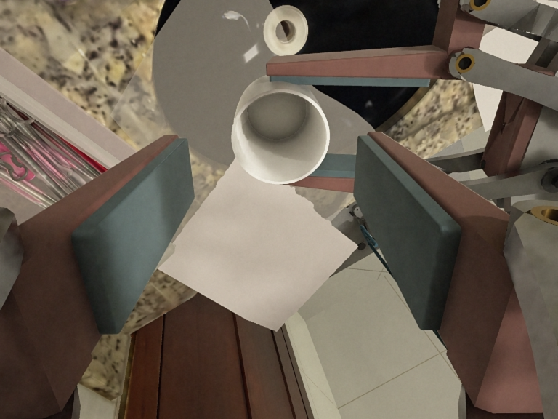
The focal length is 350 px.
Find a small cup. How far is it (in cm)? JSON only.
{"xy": [297, 138], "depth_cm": 17.1}
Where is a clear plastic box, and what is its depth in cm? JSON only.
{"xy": [113, 152], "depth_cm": 30.8}
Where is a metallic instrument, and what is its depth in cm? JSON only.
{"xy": [22, 146], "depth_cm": 32.5}
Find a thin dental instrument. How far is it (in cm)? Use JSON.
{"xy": [48, 136], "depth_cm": 32.9}
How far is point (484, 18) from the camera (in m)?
0.111
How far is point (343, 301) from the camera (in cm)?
180.8
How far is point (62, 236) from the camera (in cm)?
4.9
